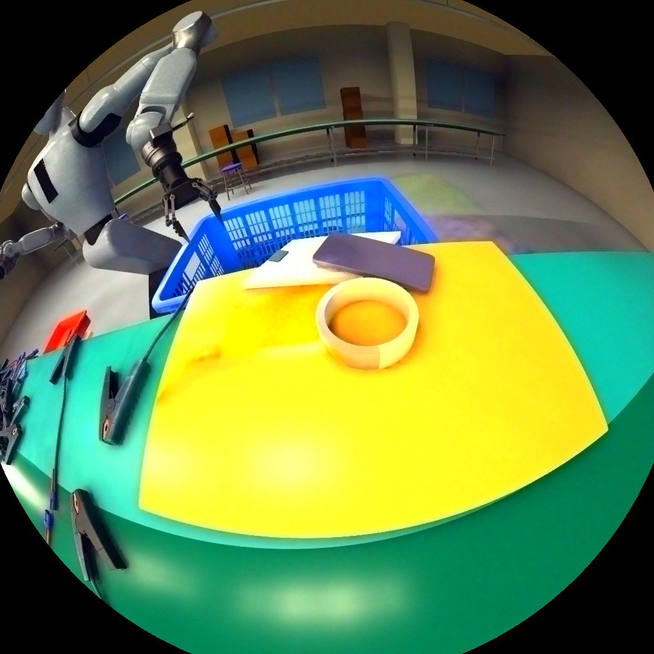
Q1. depth check: the board at (481,362) vs pixel (165,197), which is farther
[A] pixel (165,197)
[B] the board at (481,362)
A1. A

Q2. Which lies at a shorter distance from the camera: the blue plastic crate at (416,225) or pixel (69,406)?
[A] the blue plastic crate at (416,225)
[B] pixel (69,406)
A2. B

Q3. The cable clamp at (68,357): more than 0.2 m from the lens or not?
[A] No
[B] Yes
A3. B

Q4. Need depth of pixel (519,357) from the camera.
[A] 0.182 m
[B] 0.817 m
[C] 1.731 m
[D] 0.385 m
A4. A

Q5. Say which is more distant from the camera: pixel (115,379) or pixel (344,556).
[A] pixel (344,556)
[B] pixel (115,379)
A5. B

Q6. Tell me the distance from the camera to pixel (193,417).
[A] 0.336 m
[B] 0.191 m
A6. B

